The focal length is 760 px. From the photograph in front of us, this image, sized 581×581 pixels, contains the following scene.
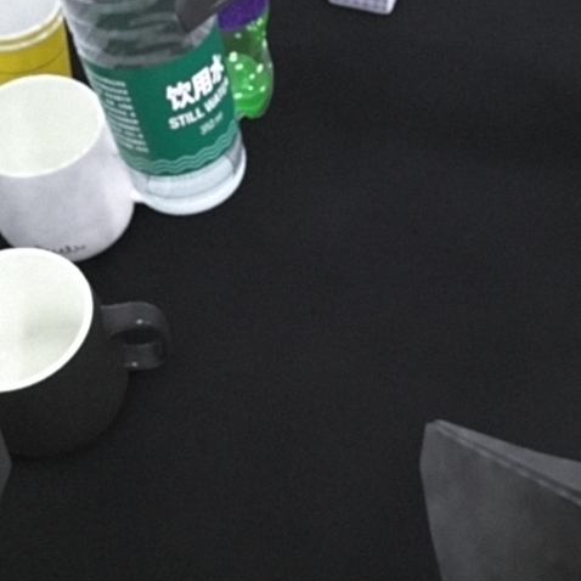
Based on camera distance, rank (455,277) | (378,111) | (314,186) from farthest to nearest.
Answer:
(378,111)
(314,186)
(455,277)

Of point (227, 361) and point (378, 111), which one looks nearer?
point (227, 361)

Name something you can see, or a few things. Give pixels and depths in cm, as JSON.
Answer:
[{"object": "clear water bottle", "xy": [127, 28], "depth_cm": 27.7}, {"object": "black mug", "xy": [13, 320], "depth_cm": 46.1}]

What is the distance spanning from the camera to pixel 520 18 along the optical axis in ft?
2.10

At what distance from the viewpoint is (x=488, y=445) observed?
10.0cm

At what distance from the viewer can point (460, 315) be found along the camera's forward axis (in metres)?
0.49

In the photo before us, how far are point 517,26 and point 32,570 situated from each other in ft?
1.79

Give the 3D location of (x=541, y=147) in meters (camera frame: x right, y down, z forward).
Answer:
(0.188, -0.107, 0.566)

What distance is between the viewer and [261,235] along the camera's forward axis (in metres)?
0.52

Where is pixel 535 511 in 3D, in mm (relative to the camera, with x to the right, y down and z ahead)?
(25, 22, 78)

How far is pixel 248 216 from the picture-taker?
532 mm

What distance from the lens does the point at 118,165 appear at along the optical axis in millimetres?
479

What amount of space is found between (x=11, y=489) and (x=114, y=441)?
0.201 ft

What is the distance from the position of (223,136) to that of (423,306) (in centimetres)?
21.3

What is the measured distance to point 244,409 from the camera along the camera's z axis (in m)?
0.46

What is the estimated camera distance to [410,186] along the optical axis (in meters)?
0.55

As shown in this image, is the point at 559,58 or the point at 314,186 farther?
the point at 559,58

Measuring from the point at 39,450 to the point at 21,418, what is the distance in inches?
1.54
